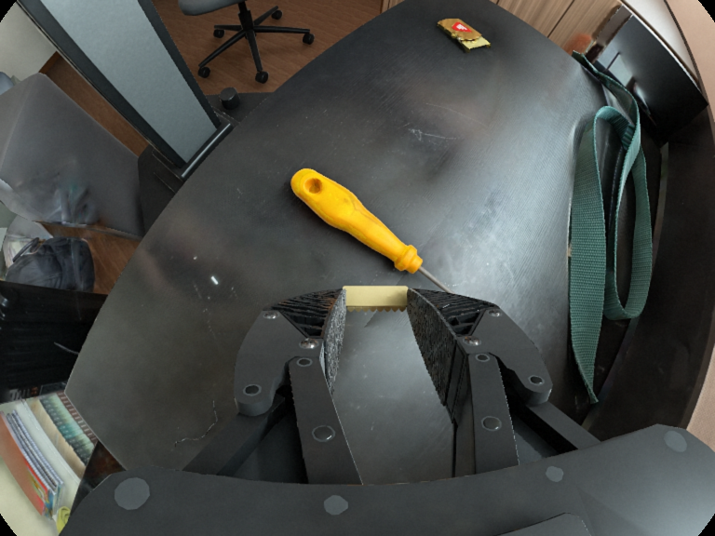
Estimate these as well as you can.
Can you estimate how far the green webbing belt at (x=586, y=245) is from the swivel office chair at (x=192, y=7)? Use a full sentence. Between the swivel office chair at (x=192, y=7) and the green webbing belt at (x=586, y=245), the distance is 1.169 meters.
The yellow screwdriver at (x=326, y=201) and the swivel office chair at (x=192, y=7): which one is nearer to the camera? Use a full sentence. Of the two, the yellow screwdriver at (x=326, y=201) and the swivel office chair at (x=192, y=7), the one nearest the camera is the yellow screwdriver.
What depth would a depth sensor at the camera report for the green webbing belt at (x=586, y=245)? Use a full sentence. In this image, the depth of the green webbing belt at (x=586, y=245) is roughly 0.199 meters.
